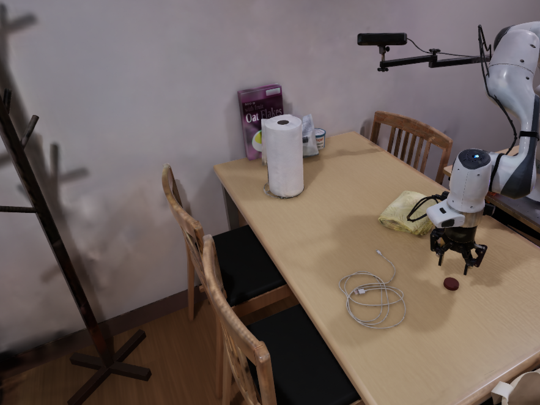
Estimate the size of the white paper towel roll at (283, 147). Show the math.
True span ~ 31.2 cm
Endpoints: (283, 115), (284, 197)
Apparent span = sqrt((284 - 283)**2 + (197 - 115)**2) = 82 px
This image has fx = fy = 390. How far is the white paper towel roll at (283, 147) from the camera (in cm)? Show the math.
Distance from the camera = focal length * true span / apparent span = 390 * 31.2 / 82 = 148.4 cm
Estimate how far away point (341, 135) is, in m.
2.01
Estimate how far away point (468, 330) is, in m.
0.98
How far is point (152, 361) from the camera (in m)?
1.77
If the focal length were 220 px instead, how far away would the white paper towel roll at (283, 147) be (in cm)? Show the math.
Distance from the camera = focal length * true span / apparent span = 220 * 31.2 / 82 = 83.7 cm
